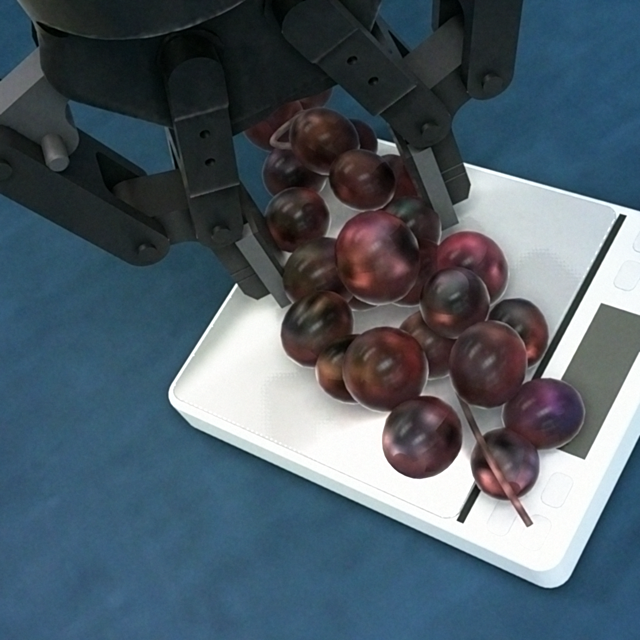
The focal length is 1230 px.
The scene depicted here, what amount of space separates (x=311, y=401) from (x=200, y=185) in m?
0.077

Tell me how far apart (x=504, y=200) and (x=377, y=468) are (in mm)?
86

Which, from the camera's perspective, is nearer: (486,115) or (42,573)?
(42,573)

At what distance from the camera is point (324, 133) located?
34.1 centimetres

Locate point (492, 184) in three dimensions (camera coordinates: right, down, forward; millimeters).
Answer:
(49, -39, 351)

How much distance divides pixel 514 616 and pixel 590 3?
203 millimetres

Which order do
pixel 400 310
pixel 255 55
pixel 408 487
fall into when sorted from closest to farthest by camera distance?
pixel 255 55 < pixel 408 487 < pixel 400 310

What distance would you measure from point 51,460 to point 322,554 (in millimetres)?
96

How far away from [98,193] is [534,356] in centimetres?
11.4

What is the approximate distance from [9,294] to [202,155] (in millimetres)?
163

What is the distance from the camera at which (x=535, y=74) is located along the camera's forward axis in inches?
15.38

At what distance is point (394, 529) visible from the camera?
32.8 cm

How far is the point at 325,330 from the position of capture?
1.012 feet

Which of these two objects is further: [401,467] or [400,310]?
[400,310]

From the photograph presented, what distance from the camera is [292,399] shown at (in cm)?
33.7

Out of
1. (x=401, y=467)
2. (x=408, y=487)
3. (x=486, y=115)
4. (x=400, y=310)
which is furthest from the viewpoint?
(x=486, y=115)

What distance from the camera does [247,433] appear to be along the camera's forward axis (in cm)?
33.7

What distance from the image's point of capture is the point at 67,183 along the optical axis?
278 millimetres

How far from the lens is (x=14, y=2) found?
0.497 metres

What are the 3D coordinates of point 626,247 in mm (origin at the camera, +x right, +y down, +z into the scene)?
(82, -19, 328)

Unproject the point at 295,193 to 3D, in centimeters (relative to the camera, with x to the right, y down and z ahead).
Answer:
(-0.7, -3.5, 33.7)

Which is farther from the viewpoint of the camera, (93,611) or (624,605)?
(93,611)

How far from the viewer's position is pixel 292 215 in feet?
1.097
